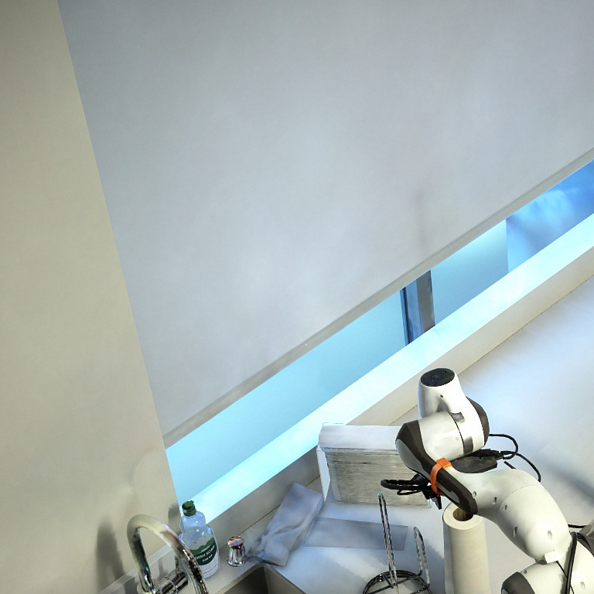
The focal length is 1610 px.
Is it more than 1 m from the camera to the chrome tap spout seen at 176,544? Return a boolean.
Answer:
true
Range to the faucet handle seen at 179,578? Report lengths in m.
Answer:
3.65 m
Range to the black wire paper towel stand seen at 418,578? Report lengths in m.
Answer:
3.64 m
